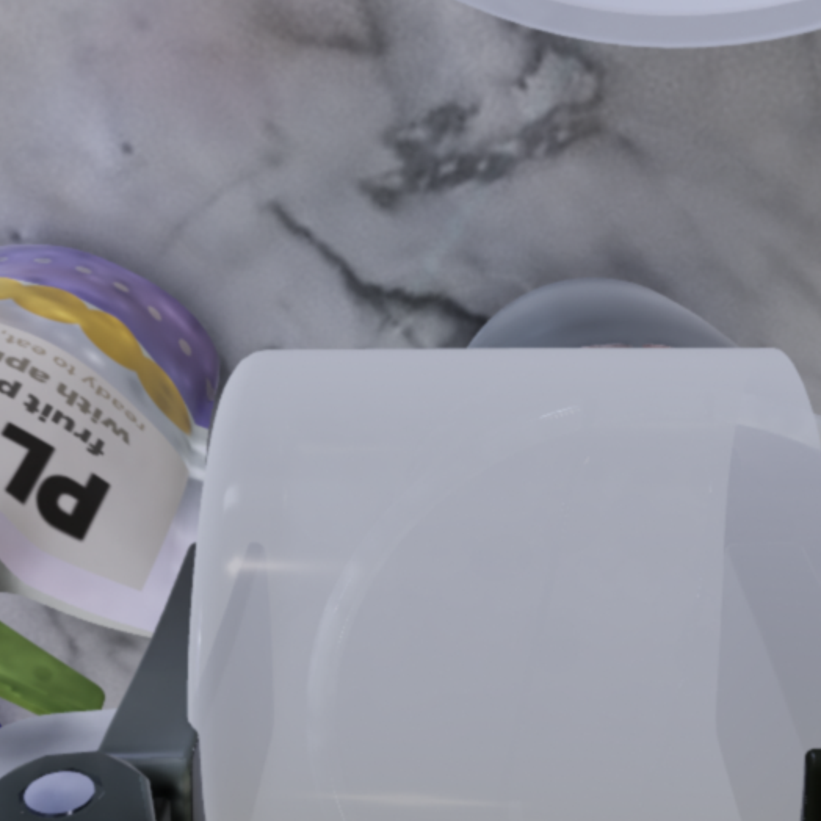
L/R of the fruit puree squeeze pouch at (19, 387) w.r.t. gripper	left
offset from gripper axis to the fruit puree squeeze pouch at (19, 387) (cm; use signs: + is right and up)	-7.8, -1.0
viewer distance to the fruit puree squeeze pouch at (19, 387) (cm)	24.1
